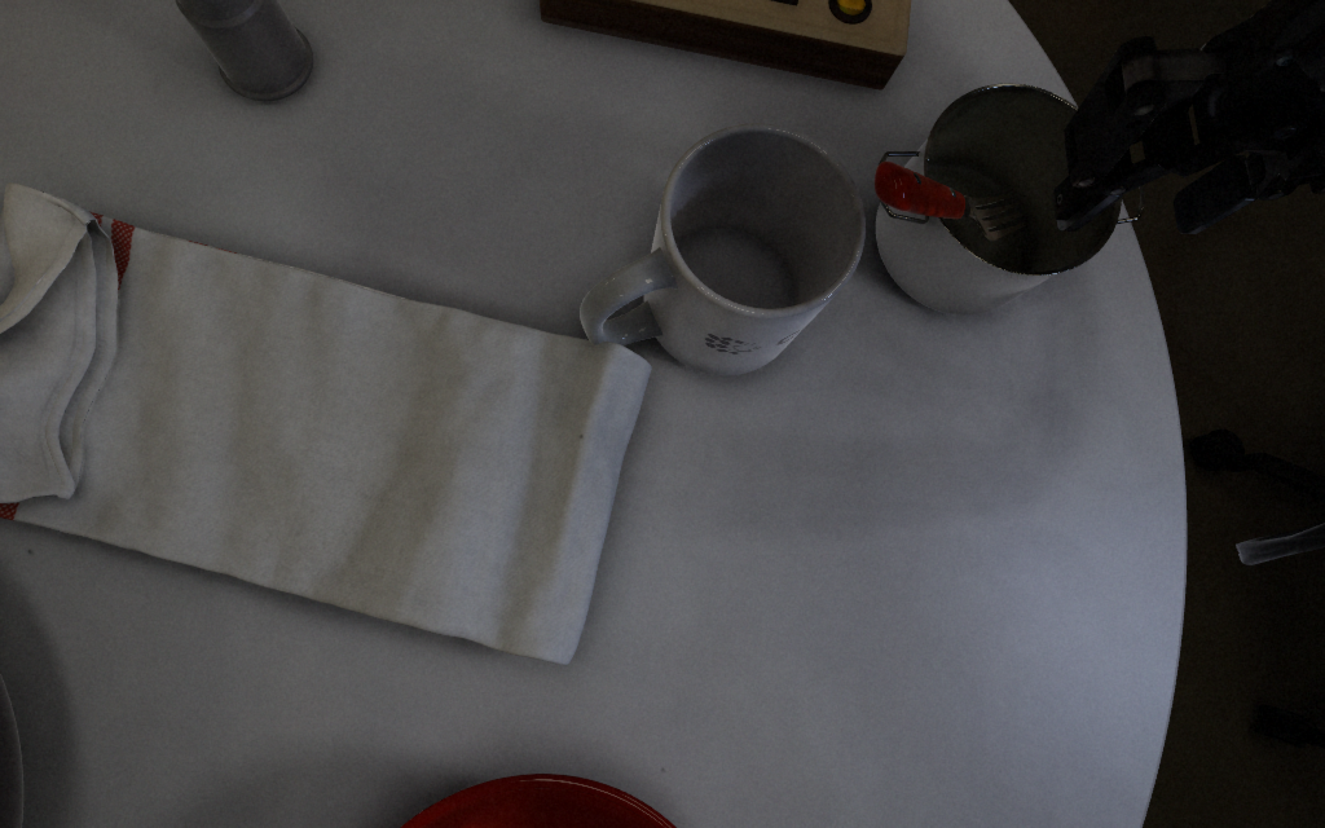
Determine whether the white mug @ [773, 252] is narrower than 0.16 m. Yes
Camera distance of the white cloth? 0.33 m
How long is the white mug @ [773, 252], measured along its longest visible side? 0.12 m
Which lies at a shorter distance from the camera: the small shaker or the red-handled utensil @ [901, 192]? The red-handled utensil
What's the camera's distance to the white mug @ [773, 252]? 0.38 m
